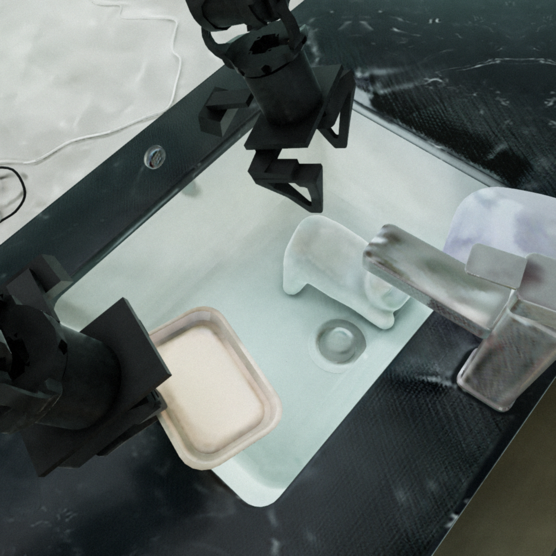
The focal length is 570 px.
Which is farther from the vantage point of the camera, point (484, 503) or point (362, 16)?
point (484, 503)

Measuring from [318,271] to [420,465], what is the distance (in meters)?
0.265

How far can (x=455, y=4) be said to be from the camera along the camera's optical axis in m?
0.733

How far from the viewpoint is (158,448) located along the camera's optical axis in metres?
0.486

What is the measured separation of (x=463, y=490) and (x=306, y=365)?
0.262 metres

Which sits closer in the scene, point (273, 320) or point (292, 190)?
point (292, 190)

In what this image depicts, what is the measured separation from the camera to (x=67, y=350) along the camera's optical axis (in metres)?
0.305

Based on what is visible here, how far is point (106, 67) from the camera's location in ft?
6.584

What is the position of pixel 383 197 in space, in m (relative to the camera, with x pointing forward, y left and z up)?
(0.733, -0.136, 0.103)

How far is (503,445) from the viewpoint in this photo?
0.467 meters

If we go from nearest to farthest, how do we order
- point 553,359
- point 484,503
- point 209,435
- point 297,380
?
1. point 553,359
2. point 209,435
3. point 297,380
4. point 484,503

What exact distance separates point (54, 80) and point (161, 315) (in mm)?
1619

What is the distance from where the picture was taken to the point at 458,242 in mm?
492

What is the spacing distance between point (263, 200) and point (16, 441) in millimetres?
418

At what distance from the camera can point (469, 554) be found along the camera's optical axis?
91.7cm

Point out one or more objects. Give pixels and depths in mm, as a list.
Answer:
- metallic tap (474,298): 410 mm

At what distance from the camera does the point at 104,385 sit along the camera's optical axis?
337 millimetres

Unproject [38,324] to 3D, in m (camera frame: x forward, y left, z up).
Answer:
(0.306, 0.129, -0.025)
